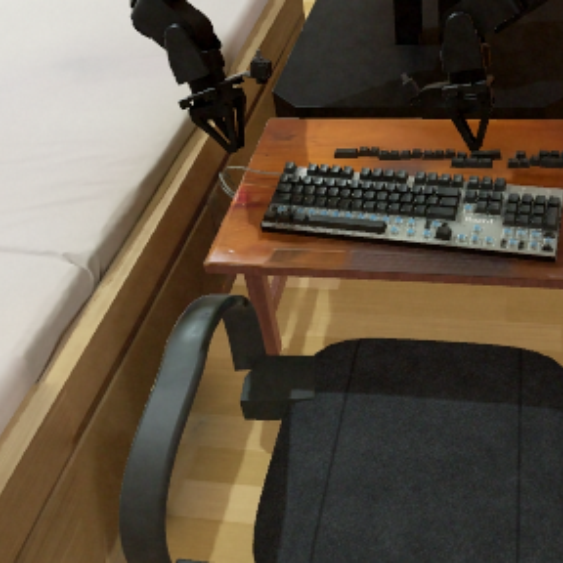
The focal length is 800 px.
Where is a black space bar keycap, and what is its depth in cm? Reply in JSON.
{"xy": [374, 225], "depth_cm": 117.3}
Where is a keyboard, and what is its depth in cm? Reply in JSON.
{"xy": [464, 196], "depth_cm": 120.6}
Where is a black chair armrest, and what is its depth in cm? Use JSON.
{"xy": [147, 452], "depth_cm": 95.9}
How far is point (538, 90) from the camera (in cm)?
154.5
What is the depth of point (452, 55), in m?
1.148
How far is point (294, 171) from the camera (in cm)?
128.2
